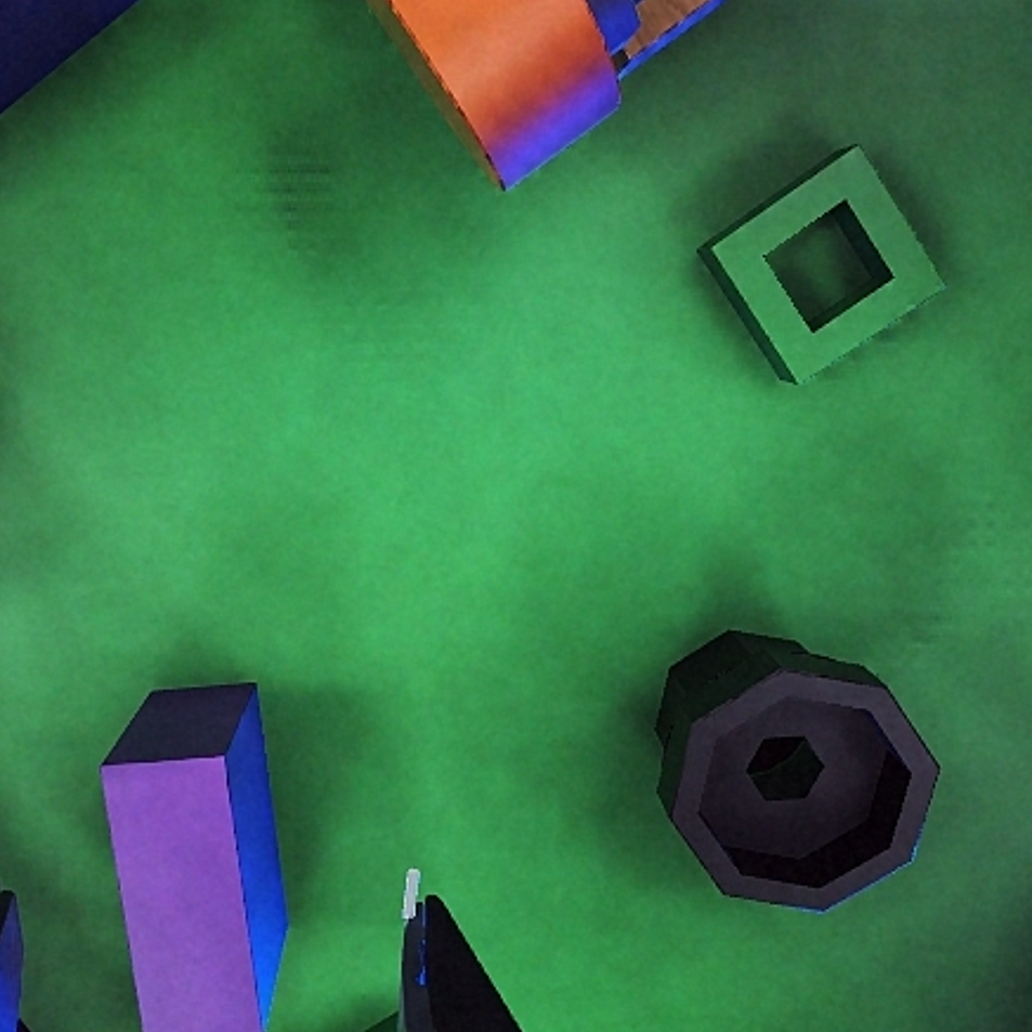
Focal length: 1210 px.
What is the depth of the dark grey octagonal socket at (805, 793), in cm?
14.5
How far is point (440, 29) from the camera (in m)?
0.098
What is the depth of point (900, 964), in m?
0.170
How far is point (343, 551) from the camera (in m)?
0.162
